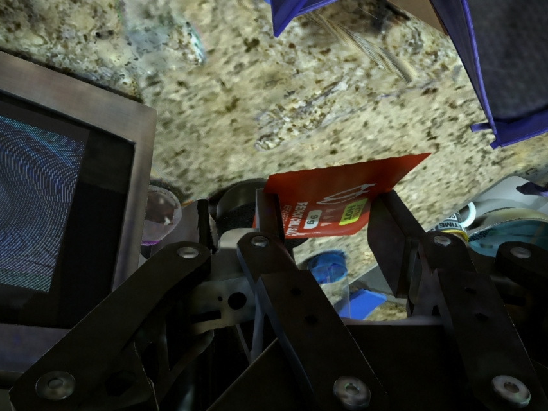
Camera-to-surface at x=327, y=130 range (centimeters)? A rough figure will do. approx. 54 cm
Please report the distance between the lens and the red chili sachet near x=333, y=207. Answer in centimeters. A rough figure will do. approx. 16 cm
The surface at x=78, y=198 closer than the surface at x=23, y=322? (Y/N) N
